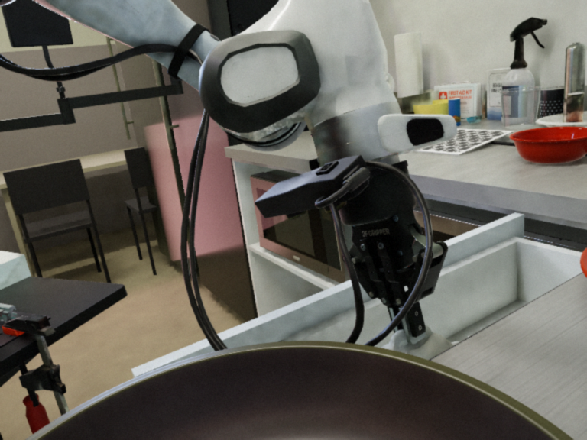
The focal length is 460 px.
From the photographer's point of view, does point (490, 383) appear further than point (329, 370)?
Yes

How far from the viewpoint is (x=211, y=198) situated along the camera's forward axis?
219.7 cm

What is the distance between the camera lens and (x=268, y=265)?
202.4cm

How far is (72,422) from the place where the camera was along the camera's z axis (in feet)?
0.896

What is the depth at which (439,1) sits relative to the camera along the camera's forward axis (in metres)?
1.769

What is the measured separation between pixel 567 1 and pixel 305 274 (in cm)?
117.0

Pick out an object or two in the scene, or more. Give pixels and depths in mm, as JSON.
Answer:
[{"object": "spray bottle", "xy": [522, 79], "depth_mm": 1432}, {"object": "red bowl", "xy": [544, 144], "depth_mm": 905}, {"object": "shiny cylinder", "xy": [576, 107], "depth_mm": 1240}, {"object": "paper roll", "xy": [409, 82], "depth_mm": 1822}, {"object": "clear plastic container", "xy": [522, 101], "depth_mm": 1335}]

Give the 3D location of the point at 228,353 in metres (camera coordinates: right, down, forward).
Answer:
(-0.045, 0.091, 0.317)

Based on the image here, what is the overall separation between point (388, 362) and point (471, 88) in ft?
5.102

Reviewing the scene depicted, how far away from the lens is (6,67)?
17.87 inches

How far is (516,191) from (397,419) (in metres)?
0.630

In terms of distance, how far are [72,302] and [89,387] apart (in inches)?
54.04

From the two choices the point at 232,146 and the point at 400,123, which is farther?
the point at 232,146

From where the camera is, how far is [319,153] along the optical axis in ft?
1.457

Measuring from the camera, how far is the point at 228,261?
7.247 feet

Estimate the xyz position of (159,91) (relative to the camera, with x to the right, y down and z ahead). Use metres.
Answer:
(-0.323, -0.310, 1.117)

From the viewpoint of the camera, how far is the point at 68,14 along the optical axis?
45.6 cm
